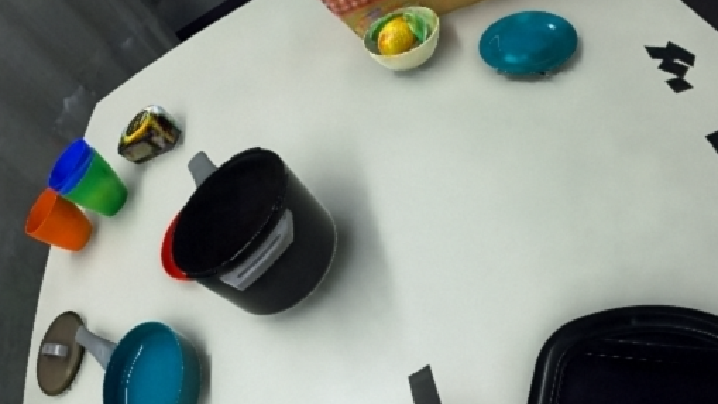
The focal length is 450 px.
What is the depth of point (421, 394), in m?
0.28
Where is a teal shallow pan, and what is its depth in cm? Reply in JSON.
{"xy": [151, 360], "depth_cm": 38.5}
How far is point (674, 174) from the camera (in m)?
0.27
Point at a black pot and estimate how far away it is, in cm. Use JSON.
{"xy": [256, 205], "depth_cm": 39.1}
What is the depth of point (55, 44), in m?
1.14
